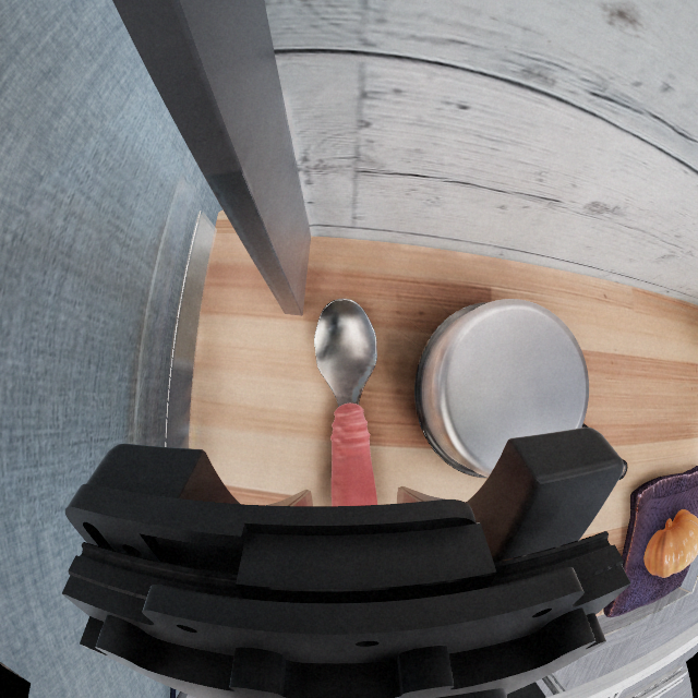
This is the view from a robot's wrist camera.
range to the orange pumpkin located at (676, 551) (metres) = 0.132
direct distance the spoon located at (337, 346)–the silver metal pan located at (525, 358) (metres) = 0.094
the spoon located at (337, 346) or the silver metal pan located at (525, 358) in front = silver metal pan
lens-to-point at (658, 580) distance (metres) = 0.145
